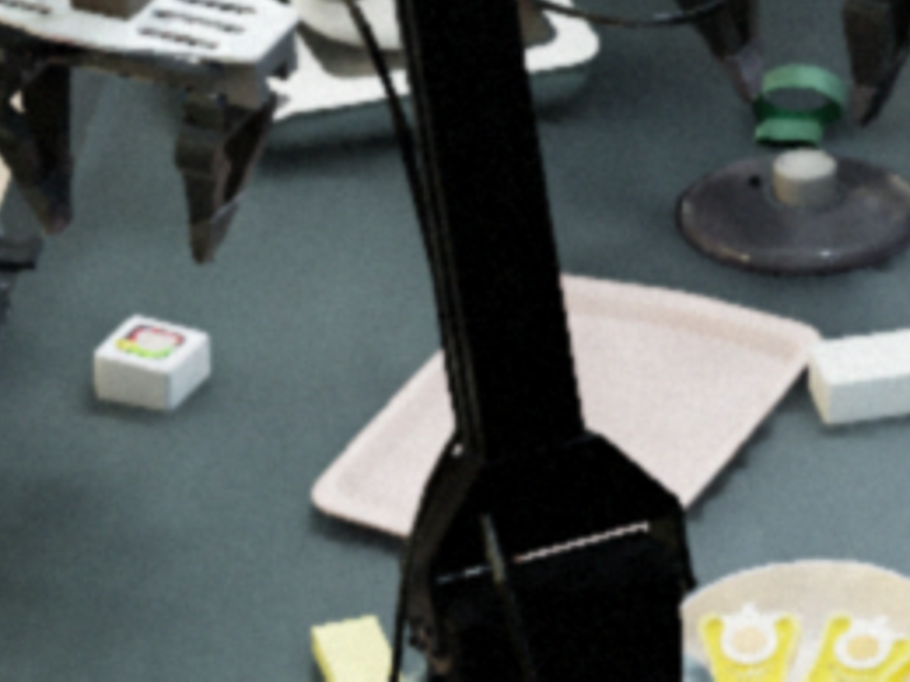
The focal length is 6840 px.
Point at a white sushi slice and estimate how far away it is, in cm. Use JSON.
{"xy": [145, 379], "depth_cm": 293.2}
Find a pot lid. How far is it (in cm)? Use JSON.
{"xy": [740, 232], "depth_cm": 306.4}
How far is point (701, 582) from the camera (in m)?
2.82
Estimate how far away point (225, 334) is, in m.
3.00
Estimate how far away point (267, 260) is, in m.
3.06
